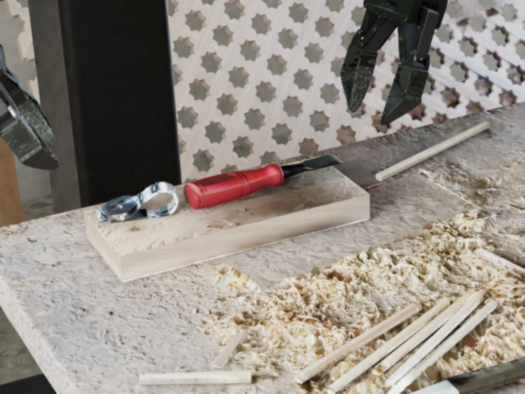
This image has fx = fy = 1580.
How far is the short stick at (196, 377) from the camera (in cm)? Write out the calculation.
Real span ≈ 10.7 cm
Edge pixels: (139, 379), (251, 376)
Span in pixels = √((251 - 139)² + (379 - 376)²) = 112 px
Depth = focal length × real span / span in pixels = 1580 × 10.7 / 112 = 150.9 cm
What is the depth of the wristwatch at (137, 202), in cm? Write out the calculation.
Real span ≈ 8.6 cm
Edge pixels: (101, 207), (177, 197)
Span in pixels = √((177 - 101)² + (207 - 197)²) = 77 px
Depth = focal length × real span / span in pixels = 1580 × 8.6 / 77 = 176.5 cm
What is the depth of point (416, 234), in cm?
174.7
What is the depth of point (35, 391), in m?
2.557
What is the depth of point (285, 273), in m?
1.684
